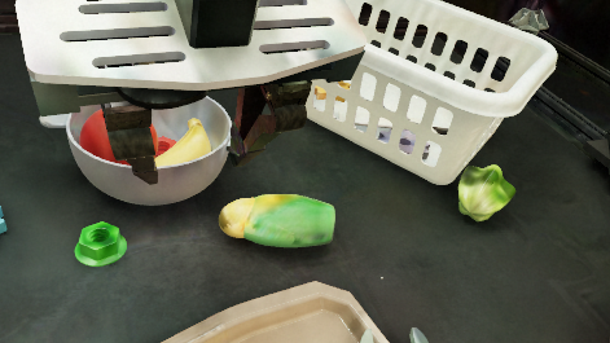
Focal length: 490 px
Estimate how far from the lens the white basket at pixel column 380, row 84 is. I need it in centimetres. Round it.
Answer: 43
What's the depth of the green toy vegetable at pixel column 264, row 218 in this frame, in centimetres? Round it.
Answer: 35
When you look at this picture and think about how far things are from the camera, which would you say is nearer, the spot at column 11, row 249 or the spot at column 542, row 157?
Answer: spot at column 11, row 249
